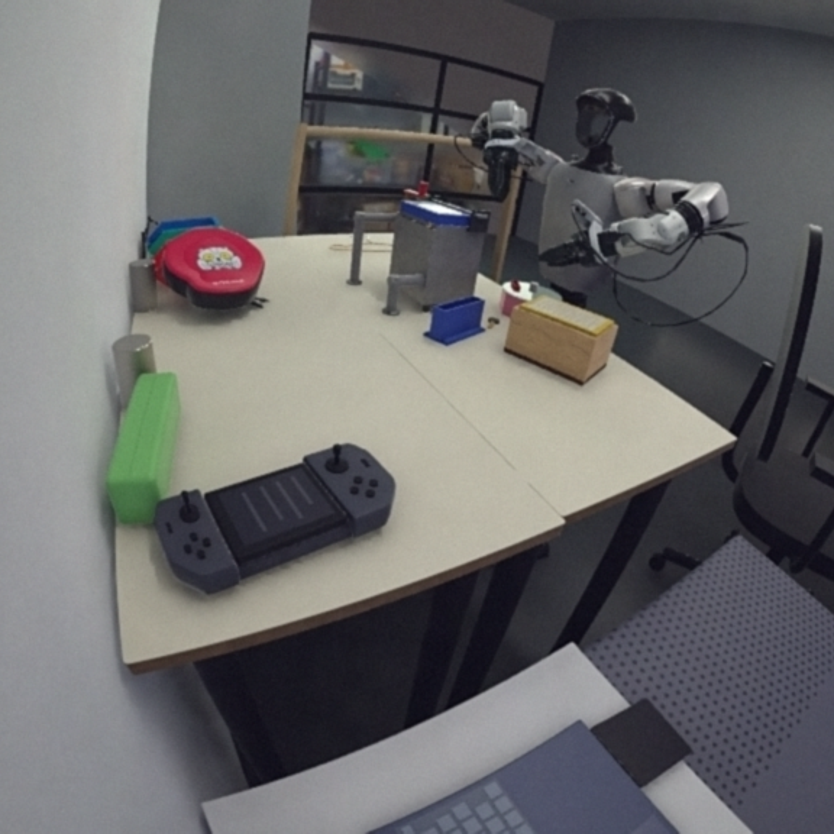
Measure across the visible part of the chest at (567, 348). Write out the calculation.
Real size ≈ 17.6 cm
Opposite edges: (506, 337), (609, 357)
Size in pixels = √((609 - 506)² + (357 - 337)²) = 105 px
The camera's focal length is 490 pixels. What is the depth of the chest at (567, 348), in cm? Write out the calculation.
Distance = focal length × real size / size in pixels = 490 × 17.6 / 105 = 82.1 cm
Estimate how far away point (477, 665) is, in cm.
74.2
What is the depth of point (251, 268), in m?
0.785
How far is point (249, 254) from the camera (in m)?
0.817
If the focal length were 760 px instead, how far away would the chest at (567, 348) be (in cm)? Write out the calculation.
Distance = focal length × real size / size in pixels = 760 × 17.6 / 105 = 127.4 cm
